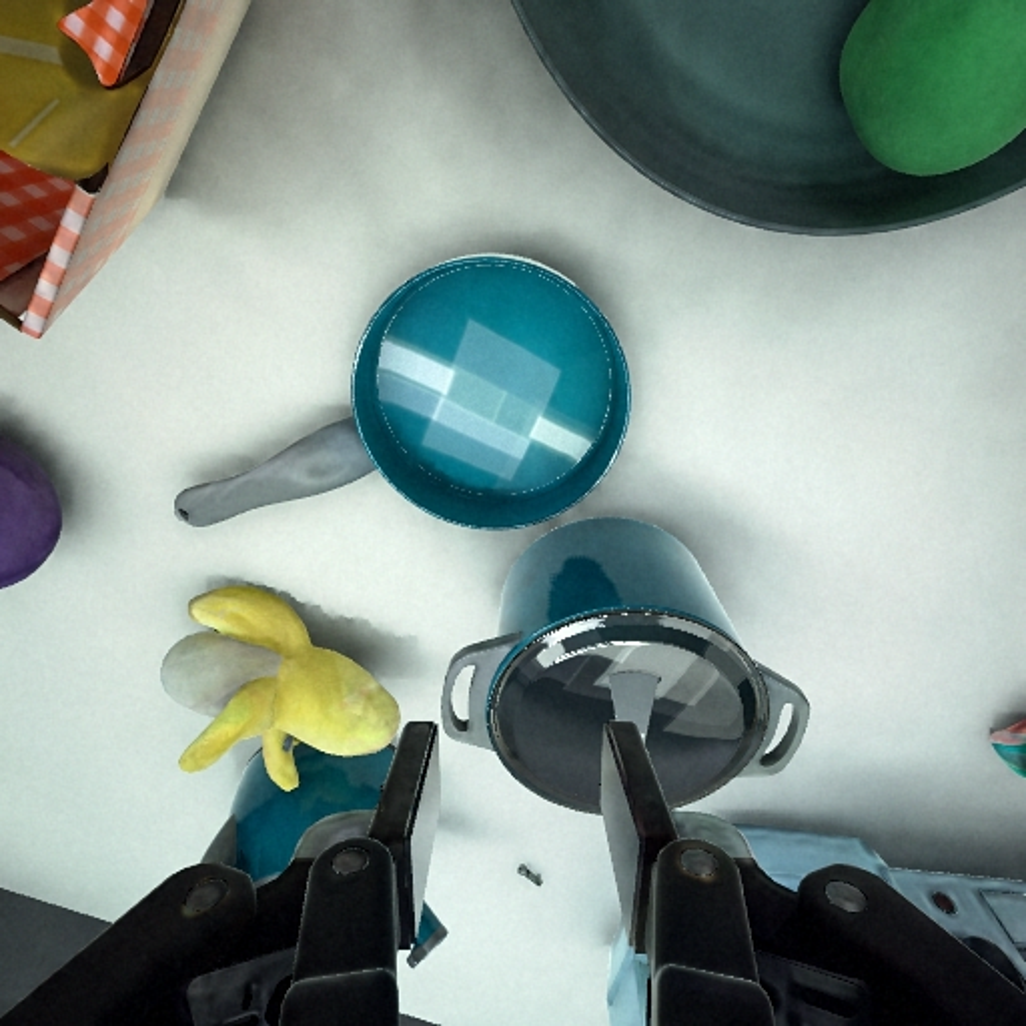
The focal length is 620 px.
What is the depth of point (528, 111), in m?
0.226
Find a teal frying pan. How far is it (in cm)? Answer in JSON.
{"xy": [491, 361], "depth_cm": 26.5}
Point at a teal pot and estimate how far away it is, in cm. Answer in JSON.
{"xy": [560, 580], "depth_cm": 25.6}
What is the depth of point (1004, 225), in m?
0.240
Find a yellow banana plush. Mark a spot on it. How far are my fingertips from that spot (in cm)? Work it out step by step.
Where the fingertips would meet: at (520, 755), depth ≈ 13.6 cm
Yellow banana plush: at (289, 676), depth ≈ 30.1 cm
Forward = object depth - fingertip depth = 30.1 - 13.6 = 16.5 cm
Right of the fingertips ≈ -11.1 cm
Down from the fingertips ≈ 2.6 cm
Straight-line distance = √(forward² + right² + down²) = √(16.5² + (-11.1)² + 2.6²) = 20.1 cm
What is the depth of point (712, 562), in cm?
31.3
